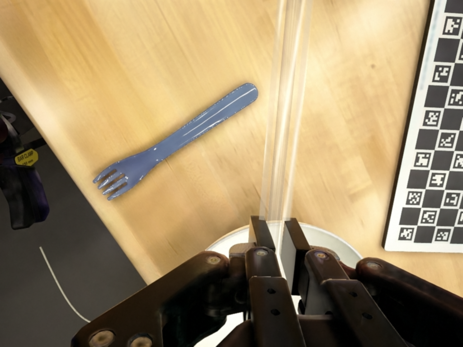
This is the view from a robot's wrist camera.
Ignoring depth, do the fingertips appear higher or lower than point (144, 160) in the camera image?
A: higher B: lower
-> B
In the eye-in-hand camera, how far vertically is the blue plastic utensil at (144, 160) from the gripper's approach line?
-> up: 0.7 cm
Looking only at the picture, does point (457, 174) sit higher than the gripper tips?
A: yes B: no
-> A
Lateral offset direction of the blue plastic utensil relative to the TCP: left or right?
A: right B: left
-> B
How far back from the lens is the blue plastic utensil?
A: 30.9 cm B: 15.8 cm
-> A
